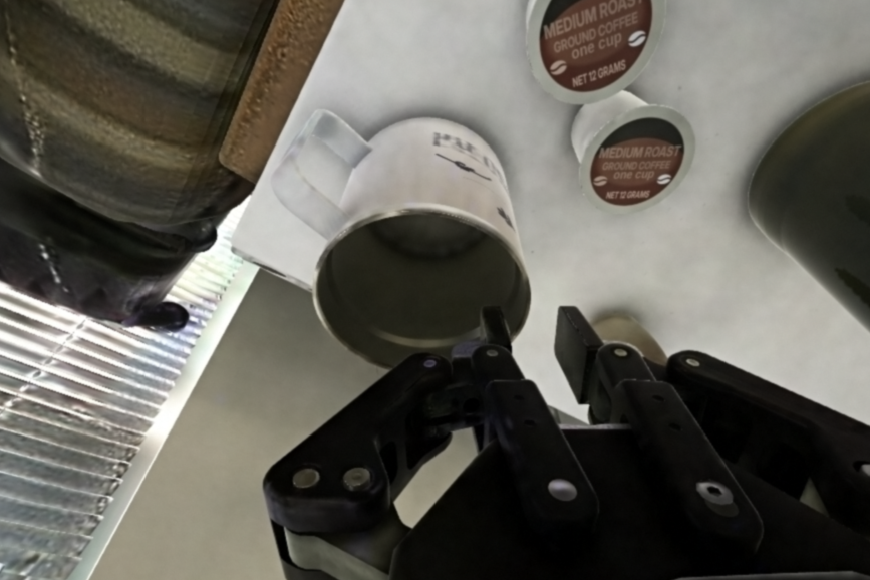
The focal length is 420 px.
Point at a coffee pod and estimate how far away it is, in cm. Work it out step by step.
Pixel: (594, 13)
Edge pixels: (526, 23), (664, 23)
Span in the image = 664 - 526 = 138 px
Physical span: about 5.0 cm
Distance = focal length * physical span / span in the image = 420 * 5.0 / 138 = 15.2 cm
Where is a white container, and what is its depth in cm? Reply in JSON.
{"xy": [384, 290], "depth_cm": 23.2}
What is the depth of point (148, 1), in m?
0.22
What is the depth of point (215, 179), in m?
0.32
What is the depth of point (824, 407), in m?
0.10
